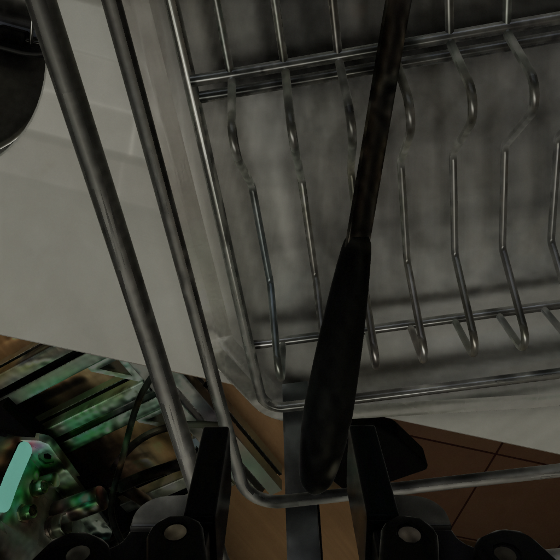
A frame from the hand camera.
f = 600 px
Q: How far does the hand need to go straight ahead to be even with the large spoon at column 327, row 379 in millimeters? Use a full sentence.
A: Only counting the approach direction, the large spoon at column 327, row 379 is forward of the fingertip plane by 95 mm.
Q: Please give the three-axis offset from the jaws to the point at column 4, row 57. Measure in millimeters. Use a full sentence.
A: Seen from the gripper's frame, the fingertips reach the point at column 4, row 57 by moving 218 mm left, 112 mm up and 355 mm forward.
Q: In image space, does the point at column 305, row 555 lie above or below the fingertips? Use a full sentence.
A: In the 2D image, the point at column 305, row 555 is below the fingertips.
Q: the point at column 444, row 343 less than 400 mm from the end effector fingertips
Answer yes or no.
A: Yes
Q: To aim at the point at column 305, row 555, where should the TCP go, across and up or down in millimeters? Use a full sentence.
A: For a straight-on approach to the point at column 305, row 555, shift the end effector 10 mm right and 113 mm down.
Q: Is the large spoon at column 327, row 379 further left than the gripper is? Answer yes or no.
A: No
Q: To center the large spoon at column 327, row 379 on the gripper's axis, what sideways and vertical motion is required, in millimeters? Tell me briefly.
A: Move the gripper 19 mm right and 28 mm down.
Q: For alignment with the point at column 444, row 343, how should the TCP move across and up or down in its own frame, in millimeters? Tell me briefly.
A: Move 95 mm right and 51 mm down.
